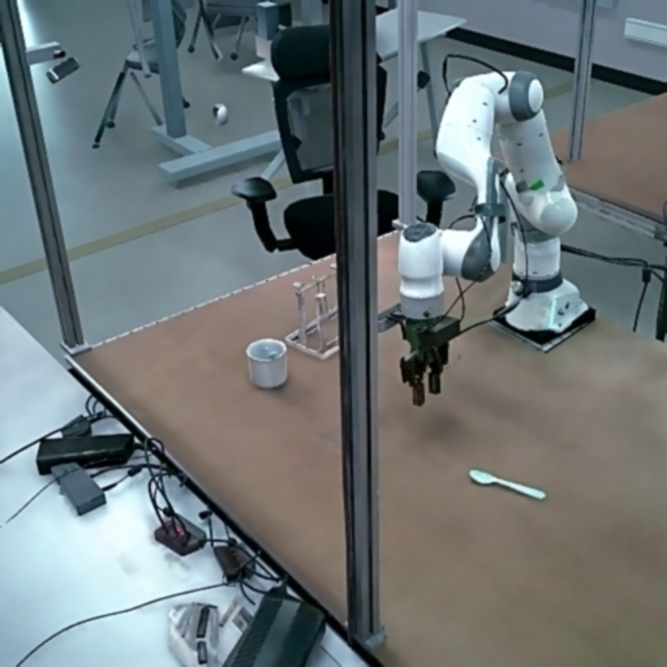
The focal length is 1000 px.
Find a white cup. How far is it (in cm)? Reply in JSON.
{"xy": [265, 371], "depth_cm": 237.7}
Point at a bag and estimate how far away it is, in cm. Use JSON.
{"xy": [184, 627], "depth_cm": 178.9}
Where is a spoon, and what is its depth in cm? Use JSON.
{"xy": [529, 491], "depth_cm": 204.6}
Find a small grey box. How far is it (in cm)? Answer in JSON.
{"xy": [84, 486], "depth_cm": 210.5}
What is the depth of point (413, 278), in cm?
196.9
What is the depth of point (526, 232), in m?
2.457
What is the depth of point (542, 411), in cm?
229.0
